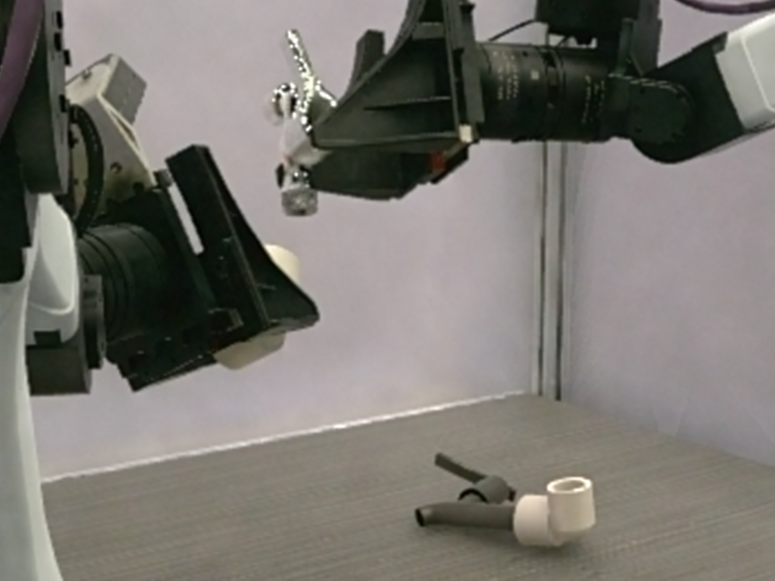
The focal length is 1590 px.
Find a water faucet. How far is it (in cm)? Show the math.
Location: (291, 104)
Edges: (289, 215), (304, 49)
Size in pixels = √((304 - 289)² + (215 - 49)²) = 167 px
Physical size ≈ 9.3 cm
Depth = focal length · physical size / size in pixels = 1590 · 9.3 / 167 = 88.5 cm
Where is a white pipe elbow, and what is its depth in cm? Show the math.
Location: (539, 528)
Edges: (515, 512), (594, 512)
Size in pixels = 594 - 515 = 79 px
Physical size ≈ 6.0 cm
Depth = focal length · physical size / size in pixels = 1590 · 6.0 / 79 = 120.8 cm
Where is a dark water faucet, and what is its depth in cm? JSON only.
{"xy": [480, 505], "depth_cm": 122.8}
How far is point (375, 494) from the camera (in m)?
1.338
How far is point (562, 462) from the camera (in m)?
1.424
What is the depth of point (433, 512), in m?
1.245
